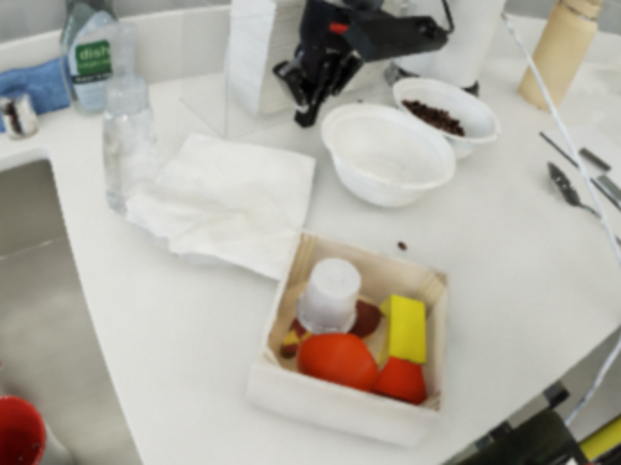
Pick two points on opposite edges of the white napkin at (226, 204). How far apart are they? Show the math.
Real size ≈ 15.5 cm
Edge pixels: (152, 190), (304, 219)
Size in pixels = √((304 - 152)² + (219 - 190)²) = 155 px
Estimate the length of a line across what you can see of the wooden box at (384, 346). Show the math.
Real size ≈ 13.3 cm
Edge pixels: (269, 314), (448, 365)
Size in pixels = √((448 - 269)² + (365 - 314)²) = 186 px
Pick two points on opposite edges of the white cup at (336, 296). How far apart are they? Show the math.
Real size ≈ 4.4 cm
Edge pixels: (301, 293), (356, 299)
Size in pixels = √((356 - 301)² + (299 - 293)²) = 55 px
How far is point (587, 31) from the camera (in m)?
0.60
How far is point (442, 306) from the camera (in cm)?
35.3
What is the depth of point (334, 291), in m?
0.34
